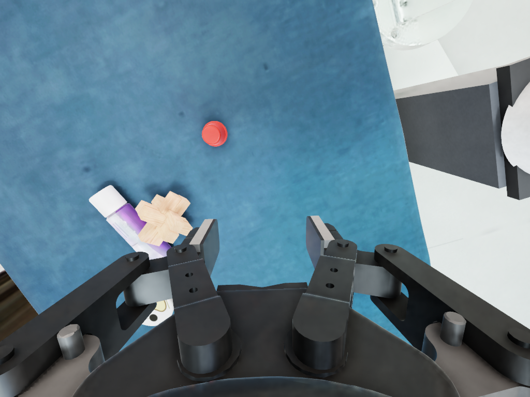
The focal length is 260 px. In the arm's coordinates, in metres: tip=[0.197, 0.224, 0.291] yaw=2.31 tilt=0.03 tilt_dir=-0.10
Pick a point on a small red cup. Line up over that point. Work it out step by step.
Small red cup: pixel (210, 132)
Spot straight below the gripper: (265, 171)
Error right in the picture ≈ -0.063 m
Error up in the picture ≈ 0.053 m
Picture right, in the arm's axes = (cos(yaw), sin(yaw)) = (cos(2.31), sin(2.31)) = (-0.674, 0.739)
Picture up, in the arm's axes = (-sin(yaw), cos(yaw)) = (-0.739, -0.674)
Move = error right × picture right + error up × picture up = -0.063 × (-0.674, 0.739) + 0.053 × (-0.739, -0.674) = (0.003, -0.082) m
Goal = tip + move = (0.197, 0.224) + (0.003, -0.082) = (0.200, 0.142) m
Distance to move = √(0.003² + (-0.082)²) = 0.082 m
Already lined up (within 0.02 m)? 0.082 ≥ 0.02, so no
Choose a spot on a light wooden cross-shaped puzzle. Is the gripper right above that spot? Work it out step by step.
Light wooden cross-shaped puzzle: pixel (171, 211)
Spot straight below the gripper: (265, 171)
Error right in the picture ≈ -0.116 m
Error up in the picture ≈ -0.040 m
Picture right, in the arm's axes = (cos(yaw), sin(yaw)) = (cos(2.31), sin(2.31)) = (-0.674, 0.739)
Picture up, in the arm's axes = (-sin(yaw), cos(yaw)) = (-0.739, -0.674)
Move = error right × picture right + error up × picture up = -0.116 × (-0.674, 0.739) + (-0.040) × (-0.739, -0.674) = (0.108, -0.059) m
Goal = tip + move = (0.197, 0.224) + (0.108, -0.059) = (0.305, 0.165) m
Distance to move = √(0.108² + (-0.059)²) = 0.123 m
Lined up (within 0.02 m)? 0.123 ≥ 0.02, so no
